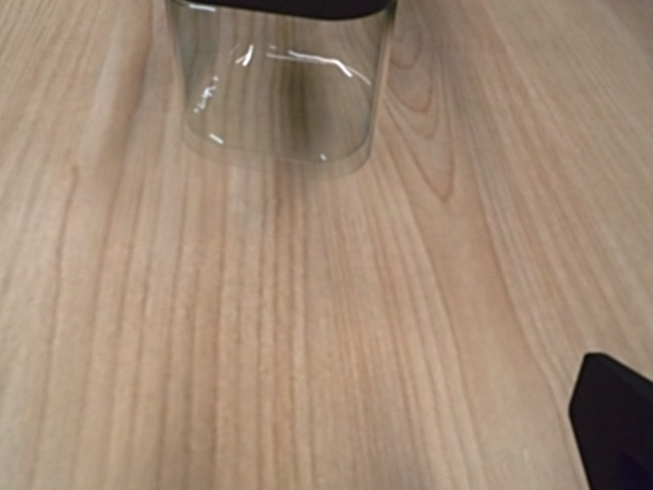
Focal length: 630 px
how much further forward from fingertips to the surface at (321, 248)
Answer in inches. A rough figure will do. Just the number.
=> 3
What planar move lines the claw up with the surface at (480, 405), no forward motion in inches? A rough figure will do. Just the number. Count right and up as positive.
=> [2, -2]
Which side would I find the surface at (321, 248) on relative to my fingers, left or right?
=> right
